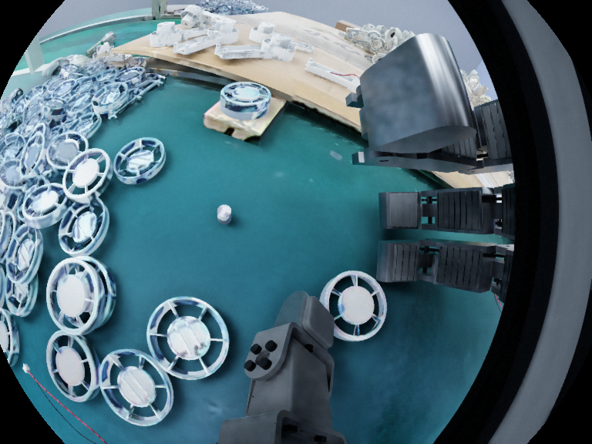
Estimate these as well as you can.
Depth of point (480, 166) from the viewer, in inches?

2.5 in

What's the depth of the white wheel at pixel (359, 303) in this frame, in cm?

10.9 cm

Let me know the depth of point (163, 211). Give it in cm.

11.4 cm

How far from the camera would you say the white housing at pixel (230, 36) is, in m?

0.183 m

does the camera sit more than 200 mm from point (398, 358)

no

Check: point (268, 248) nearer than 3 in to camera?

no

